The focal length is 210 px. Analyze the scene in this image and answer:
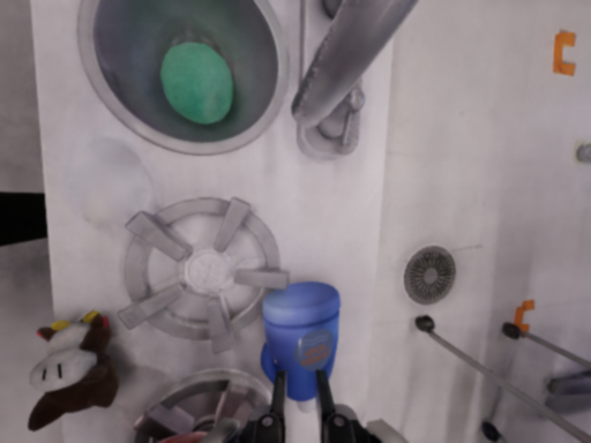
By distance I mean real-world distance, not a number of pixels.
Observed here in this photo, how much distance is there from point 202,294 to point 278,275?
2.96 inches

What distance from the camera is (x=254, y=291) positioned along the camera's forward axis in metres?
0.209

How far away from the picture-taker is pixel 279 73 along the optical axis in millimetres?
196

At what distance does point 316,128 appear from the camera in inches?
7.51

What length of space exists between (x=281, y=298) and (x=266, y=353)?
5.0 centimetres

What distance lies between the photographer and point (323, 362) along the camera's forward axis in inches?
7.45

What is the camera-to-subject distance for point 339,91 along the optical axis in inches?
3.27

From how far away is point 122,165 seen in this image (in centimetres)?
17.8

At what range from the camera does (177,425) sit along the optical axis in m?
0.191

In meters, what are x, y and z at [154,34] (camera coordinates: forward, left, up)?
(0.206, 0.137, 0.182)

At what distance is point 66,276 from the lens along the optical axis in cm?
17.8

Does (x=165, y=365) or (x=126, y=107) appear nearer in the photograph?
(x=126, y=107)

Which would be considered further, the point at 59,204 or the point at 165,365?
the point at 165,365

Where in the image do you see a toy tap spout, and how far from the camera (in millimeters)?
[374, 28], 63 millimeters

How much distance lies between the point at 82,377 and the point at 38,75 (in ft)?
0.762

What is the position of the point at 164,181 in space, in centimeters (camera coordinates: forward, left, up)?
(18.6, 11.5, 3.5)

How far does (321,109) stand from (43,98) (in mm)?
221
